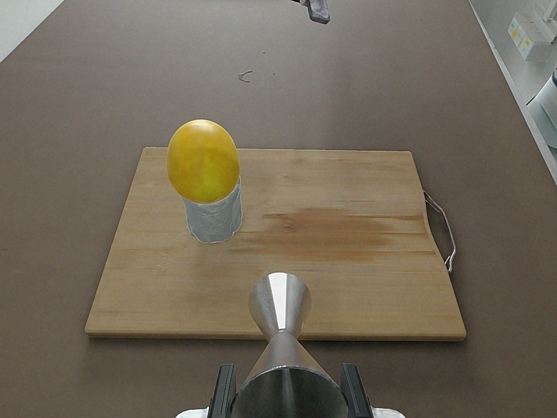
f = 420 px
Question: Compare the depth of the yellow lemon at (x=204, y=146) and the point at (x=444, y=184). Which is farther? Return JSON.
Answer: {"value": "point at (x=444, y=184)"}

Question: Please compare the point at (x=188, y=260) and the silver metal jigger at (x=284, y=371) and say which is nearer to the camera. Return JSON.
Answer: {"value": "silver metal jigger at (x=284, y=371)"}

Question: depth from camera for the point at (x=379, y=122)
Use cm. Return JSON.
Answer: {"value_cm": 57.7}

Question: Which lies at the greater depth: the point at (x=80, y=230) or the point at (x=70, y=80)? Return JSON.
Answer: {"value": "point at (x=70, y=80)"}

